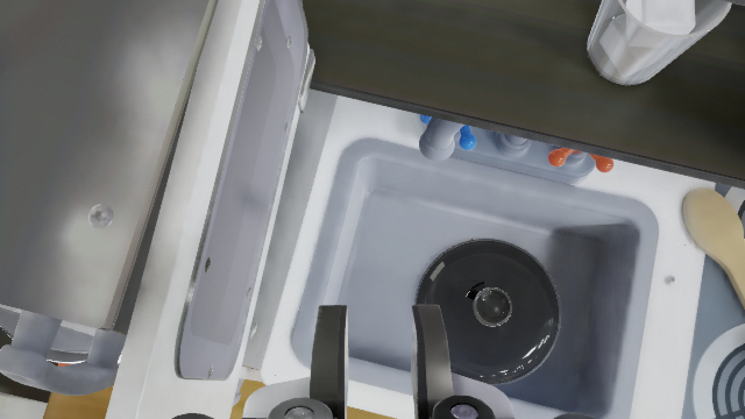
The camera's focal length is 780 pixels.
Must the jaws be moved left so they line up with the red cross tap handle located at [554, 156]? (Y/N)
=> N.
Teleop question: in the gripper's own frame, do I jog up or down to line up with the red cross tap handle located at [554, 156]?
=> Down.
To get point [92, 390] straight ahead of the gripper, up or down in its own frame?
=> Down.
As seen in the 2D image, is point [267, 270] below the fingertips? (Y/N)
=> N.
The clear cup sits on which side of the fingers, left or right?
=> Right.
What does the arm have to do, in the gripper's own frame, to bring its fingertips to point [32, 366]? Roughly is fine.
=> 0.12 m to the left, 0.06 m down and 0.07 m forward.
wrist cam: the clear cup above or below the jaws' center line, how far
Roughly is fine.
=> 0.02 m up.
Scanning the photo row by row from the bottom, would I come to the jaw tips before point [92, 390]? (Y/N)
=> N.
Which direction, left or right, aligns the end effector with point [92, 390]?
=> Left.
